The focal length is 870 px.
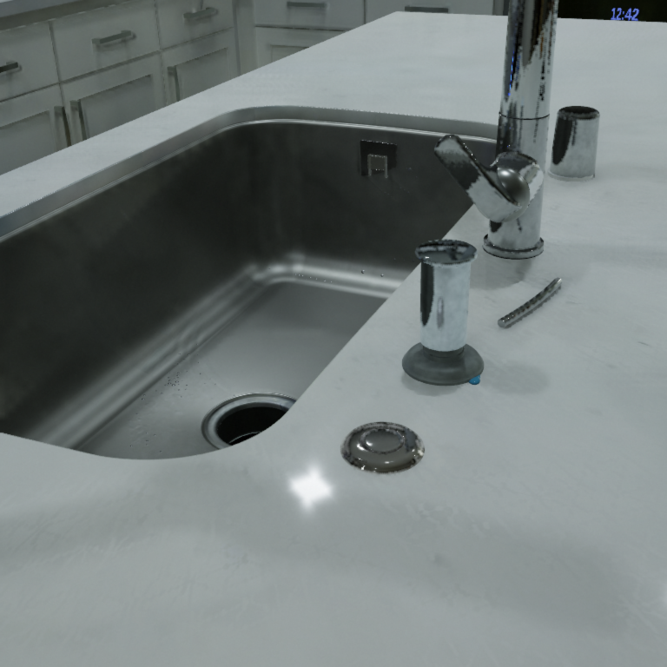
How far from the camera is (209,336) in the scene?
3.621 feet

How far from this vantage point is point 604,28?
64.11 inches

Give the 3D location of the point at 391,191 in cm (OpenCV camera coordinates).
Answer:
(7.7, -19.0, 116.5)

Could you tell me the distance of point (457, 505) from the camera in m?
0.442

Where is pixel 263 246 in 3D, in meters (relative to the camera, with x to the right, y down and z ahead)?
(-0.101, -0.126, 1.253)

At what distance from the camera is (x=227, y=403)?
990 mm

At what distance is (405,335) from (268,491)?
186 millimetres

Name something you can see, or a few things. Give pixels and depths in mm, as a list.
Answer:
- chrome air gap cap [571, 155]: 864 mm
- chrome soap dispenser stem [448, 307]: 530 mm
- slender metal rod [548, 292]: 643 mm
- round metal disc [388, 442]: 481 mm
- faucet lever handle [499, 193]: 638 mm

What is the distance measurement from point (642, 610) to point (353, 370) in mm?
241

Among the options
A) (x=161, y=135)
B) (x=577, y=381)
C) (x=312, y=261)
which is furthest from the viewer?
(x=312, y=261)

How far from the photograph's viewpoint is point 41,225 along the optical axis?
2.872ft

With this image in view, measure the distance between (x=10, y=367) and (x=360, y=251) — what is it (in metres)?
0.528

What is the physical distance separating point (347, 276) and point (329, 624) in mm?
875

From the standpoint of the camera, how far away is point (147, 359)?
1036mm

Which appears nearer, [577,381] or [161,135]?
[577,381]

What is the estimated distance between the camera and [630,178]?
0.877 m

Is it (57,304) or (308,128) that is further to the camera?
(308,128)

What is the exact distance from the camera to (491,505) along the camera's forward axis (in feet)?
1.450
